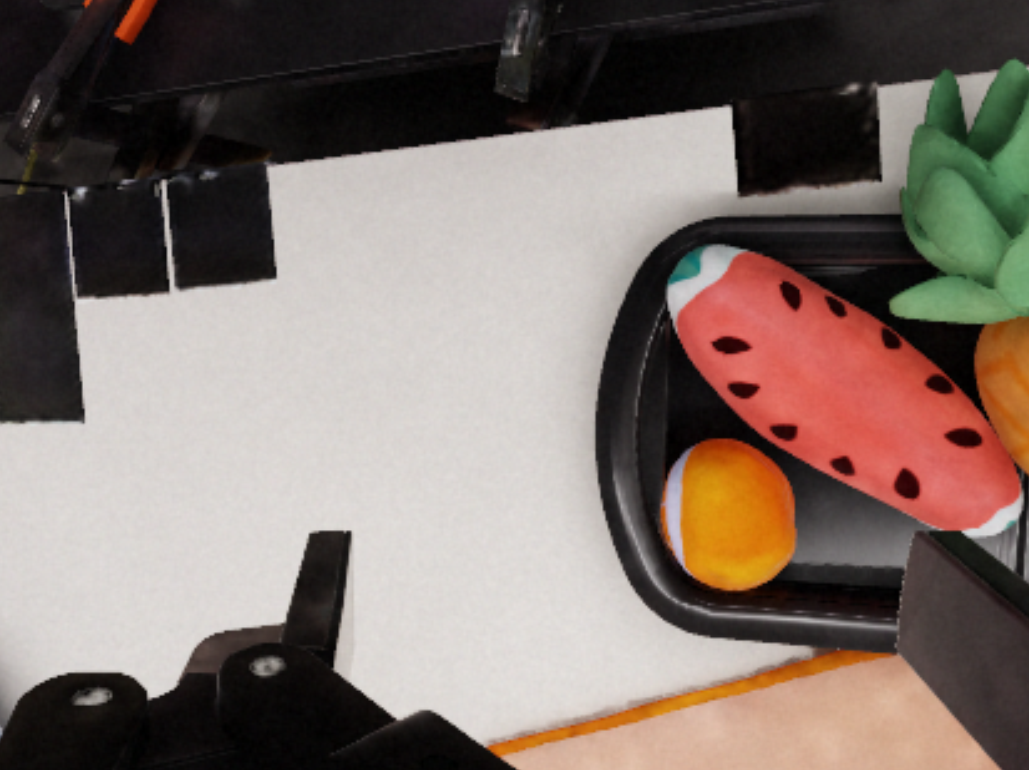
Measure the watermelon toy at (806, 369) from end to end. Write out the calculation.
Physical size ≈ 13.1 cm
Endpoints: (668, 289), (1023, 496)
Size in the image = √((1023 − 668)² + (496 − 289)²) = 411 px
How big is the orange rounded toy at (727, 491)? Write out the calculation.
Physical size ≈ 5.6 cm
Endpoints: (727, 438), (727, 590)
Size in the image = 590 − 438 = 152 px
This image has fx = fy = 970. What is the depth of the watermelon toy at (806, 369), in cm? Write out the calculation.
Distance = focal length × physical size / size in the image = 970 × 13.1 / 411 = 30.9 cm
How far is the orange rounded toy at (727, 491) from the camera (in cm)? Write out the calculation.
Distance = focal length × physical size / size in the image = 970 × 5.6 / 152 = 35.7 cm
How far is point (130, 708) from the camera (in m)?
0.103
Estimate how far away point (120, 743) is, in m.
0.098
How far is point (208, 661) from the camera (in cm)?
12.0
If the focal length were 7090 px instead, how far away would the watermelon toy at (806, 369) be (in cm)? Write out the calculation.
Distance = focal length × physical size / size in the image = 7090 × 13.1 / 411 = 226.0 cm
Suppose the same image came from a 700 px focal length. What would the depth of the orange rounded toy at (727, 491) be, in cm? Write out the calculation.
Distance = focal length × physical size / size in the image = 700 × 5.6 / 152 = 25.8 cm
